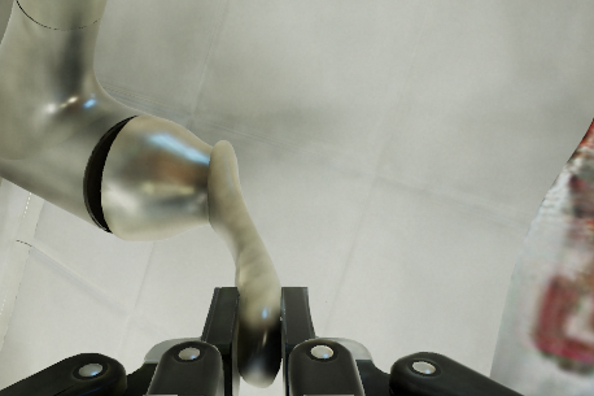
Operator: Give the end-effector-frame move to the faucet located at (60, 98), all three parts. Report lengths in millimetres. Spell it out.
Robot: Seventy-nine millimetres to the left, fifty-seven millimetres up, eighty millimetres forward.
